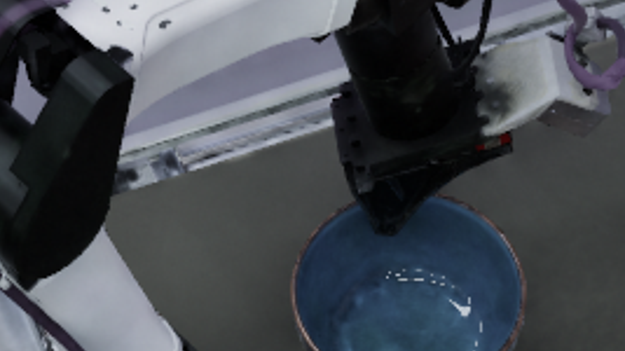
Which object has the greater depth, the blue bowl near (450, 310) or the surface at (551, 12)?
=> The surface at (551, 12).
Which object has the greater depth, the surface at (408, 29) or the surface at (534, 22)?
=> The surface at (534, 22).
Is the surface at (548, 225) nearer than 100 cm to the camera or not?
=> No.
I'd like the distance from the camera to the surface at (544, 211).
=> Maybe 213 cm.
